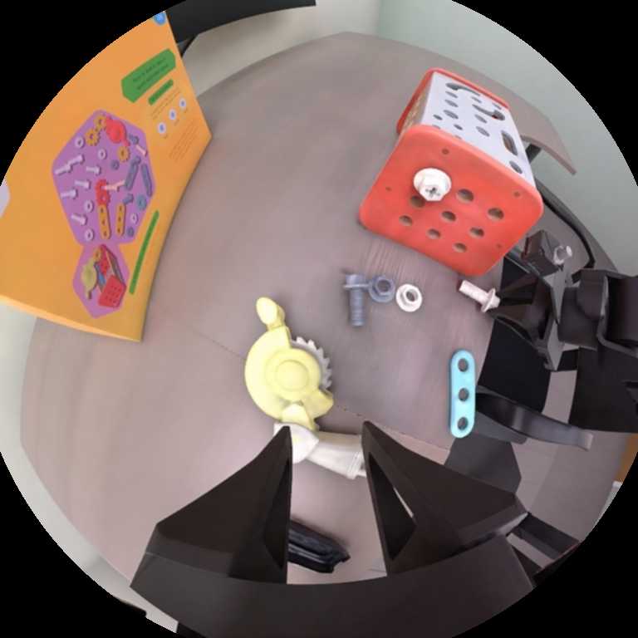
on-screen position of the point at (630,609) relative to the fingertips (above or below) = below
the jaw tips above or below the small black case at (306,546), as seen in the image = above
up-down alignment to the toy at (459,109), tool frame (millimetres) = up 245
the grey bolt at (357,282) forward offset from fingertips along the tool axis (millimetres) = 154
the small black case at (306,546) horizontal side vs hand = left
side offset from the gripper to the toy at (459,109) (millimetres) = right 144
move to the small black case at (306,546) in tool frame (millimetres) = left 17, then down 240, then forward 30
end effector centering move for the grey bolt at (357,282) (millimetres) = right 41, then up 50
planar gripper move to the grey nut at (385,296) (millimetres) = right 77, then up 32
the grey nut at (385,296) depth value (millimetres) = 257
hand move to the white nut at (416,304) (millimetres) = right 110, then up 27, then forward 155
